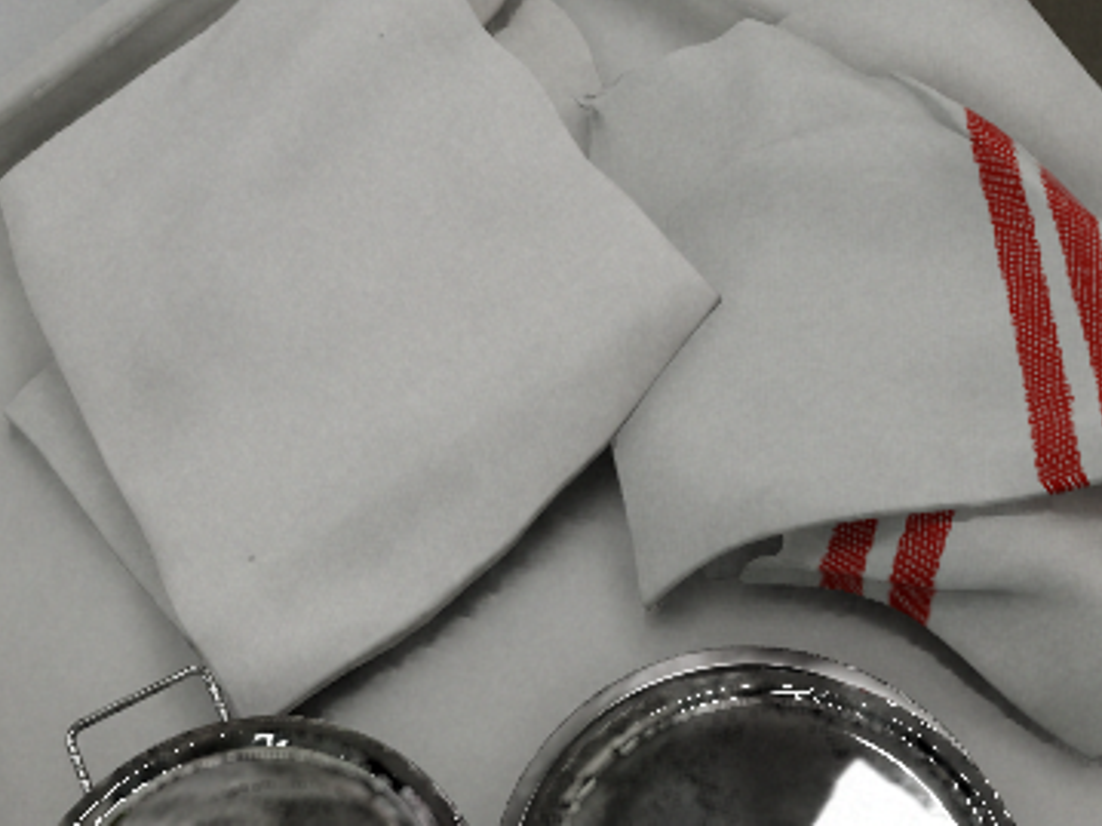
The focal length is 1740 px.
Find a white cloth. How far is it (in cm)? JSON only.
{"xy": [320, 397], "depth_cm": 41.6}
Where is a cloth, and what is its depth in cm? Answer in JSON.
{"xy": [854, 216], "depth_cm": 40.3}
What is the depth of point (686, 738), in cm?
34.5
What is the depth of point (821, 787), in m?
0.33
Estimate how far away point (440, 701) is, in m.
0.39
